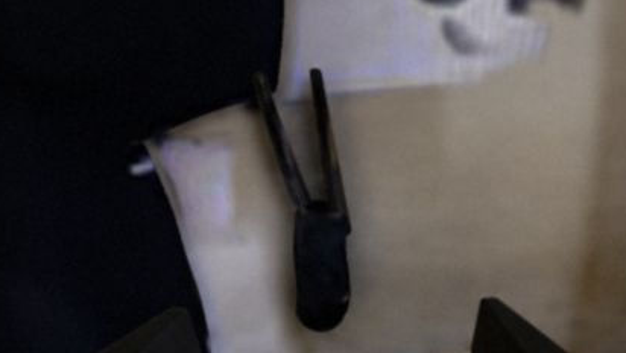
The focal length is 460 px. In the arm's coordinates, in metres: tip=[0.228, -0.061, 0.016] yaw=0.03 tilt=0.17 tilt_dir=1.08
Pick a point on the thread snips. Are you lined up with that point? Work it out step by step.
Thread snips: at (328, 253)
Spot straight below the gripper: (328, 230)
Error right in the image ~ 0.000 m
Error up in the image ~ -0.007 m
Image right, in the arm's axes = (cos(yaw), sin(yaw)) = (cos(0.03), sin(0.03)) = (1.000, 0.030)
Image up, in the arm's axes = (-sin(yaw), cos(yaw)) = (-0.030, 1.000)
Move = error right * image right + error up * image up = 0.000 * (1.000, 0.030) + (-0.007) * (-0.030, 1.000) = (0.000, -0.007) m
Target = tip + move = (0.228, -0.061) + (0.000, -0.007) = (0.228, -0.068) m
Distance to move = sqrt(0.000**2 + (-0.007)**2) = 0.007 m
Lined up (within 0.02 m)? 0.007 < 0.02, so yes
